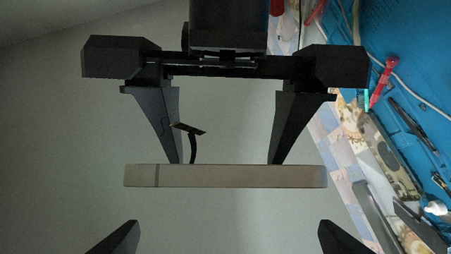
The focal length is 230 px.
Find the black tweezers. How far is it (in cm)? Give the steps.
Position in the image: (400, 111)
Opposite edges: (388, 97), (438, 156)
Apparent span = √((438 − 388)² + (156 − 97)²) = 77 px
True span ≈ 10.2 cm
Depth = focal length × true span ÷ apparent span = 230 × 10.2 ÷ 77 = 30.5 cm
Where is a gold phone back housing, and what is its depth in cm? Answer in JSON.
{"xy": [382, 149], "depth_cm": 39.5}
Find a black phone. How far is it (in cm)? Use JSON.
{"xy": [390, 245], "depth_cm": 45.8}
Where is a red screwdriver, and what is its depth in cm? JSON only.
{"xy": [394, 58], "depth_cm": 30.7}
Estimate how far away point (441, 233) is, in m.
0.324
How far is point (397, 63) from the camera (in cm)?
30.9
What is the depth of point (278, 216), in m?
1.516
